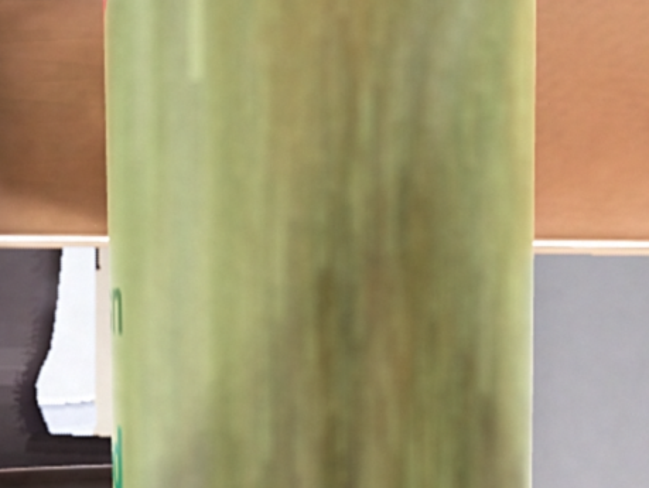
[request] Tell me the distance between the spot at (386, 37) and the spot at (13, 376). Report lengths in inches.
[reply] 5.0 in.
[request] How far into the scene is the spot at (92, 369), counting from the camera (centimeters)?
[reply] 17.2 cm.
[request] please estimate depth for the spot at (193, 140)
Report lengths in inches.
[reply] 3.2 in.
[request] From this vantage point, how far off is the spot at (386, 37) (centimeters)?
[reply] 8.0 cm.
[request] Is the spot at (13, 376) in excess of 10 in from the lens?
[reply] No.
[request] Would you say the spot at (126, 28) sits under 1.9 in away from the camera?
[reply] No.
